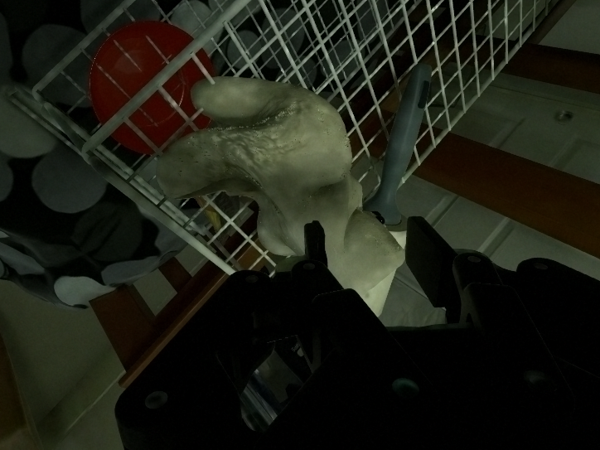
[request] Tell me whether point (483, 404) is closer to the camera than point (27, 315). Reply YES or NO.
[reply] YES.
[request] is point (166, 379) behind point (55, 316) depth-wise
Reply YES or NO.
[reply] NO.
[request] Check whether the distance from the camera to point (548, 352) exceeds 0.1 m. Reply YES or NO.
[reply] NO.
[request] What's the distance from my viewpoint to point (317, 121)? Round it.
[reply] Approx. 0.21 m.
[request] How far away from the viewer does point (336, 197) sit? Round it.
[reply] Approx. 0.23 m.
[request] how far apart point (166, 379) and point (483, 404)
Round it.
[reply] Approx. 0.06 m.
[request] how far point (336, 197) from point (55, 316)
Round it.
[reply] Approx. 1.61 m.
